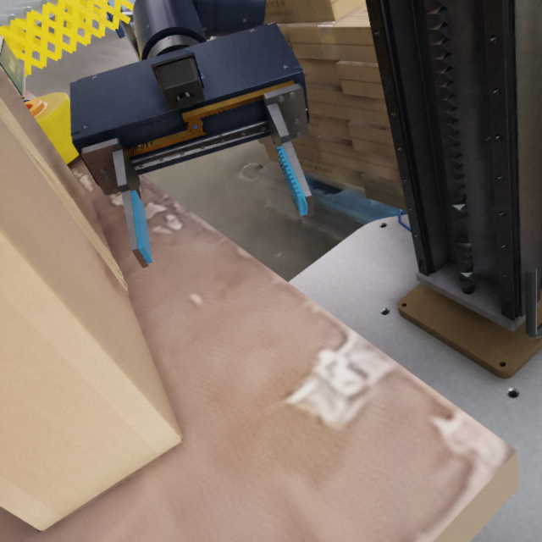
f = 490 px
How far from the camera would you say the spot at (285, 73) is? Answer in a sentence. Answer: From where the picture was taken, the spot at (285, 73) is about 32.9 cm away.
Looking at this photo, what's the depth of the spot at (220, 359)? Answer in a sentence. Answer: Looking through the camera, the spot at (220, 359) is about 25.9 cm away.
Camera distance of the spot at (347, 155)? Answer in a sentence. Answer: From the lens, the spot at (347, 155) is about 131.8 cm away.
